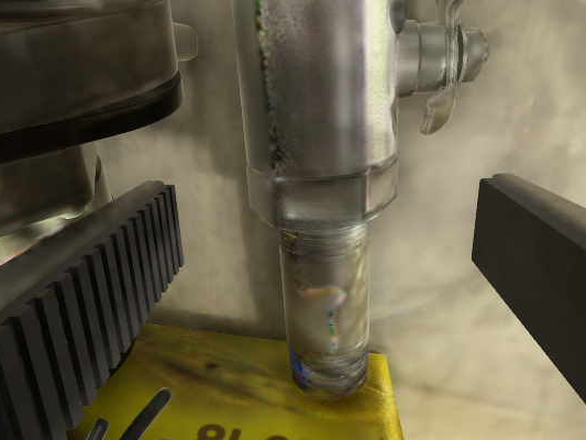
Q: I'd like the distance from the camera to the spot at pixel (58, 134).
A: 9.6 cm.
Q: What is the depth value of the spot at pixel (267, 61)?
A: 10.5 cm.
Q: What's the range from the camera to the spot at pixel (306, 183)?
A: 11.4 cm.
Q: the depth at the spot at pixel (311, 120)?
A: 10.7 cm.
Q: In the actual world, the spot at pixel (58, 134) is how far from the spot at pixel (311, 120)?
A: 5.7 cm.
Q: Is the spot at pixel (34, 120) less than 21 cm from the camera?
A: Yes.
